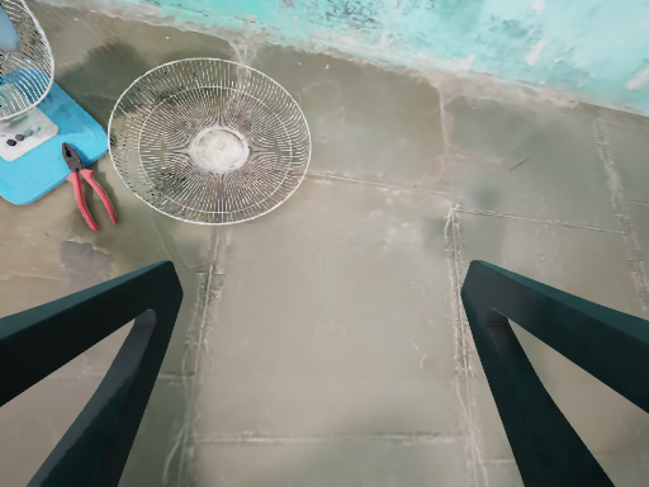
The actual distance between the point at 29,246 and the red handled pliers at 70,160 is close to 185 mm.
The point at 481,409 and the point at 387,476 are 251 mm apart.
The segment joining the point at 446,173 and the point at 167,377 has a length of 813 mm.
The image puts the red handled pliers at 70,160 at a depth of 585 mm.
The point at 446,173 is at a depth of 795 mm.
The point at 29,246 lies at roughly 561 mm from the camera.
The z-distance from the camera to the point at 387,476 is 569 mm.
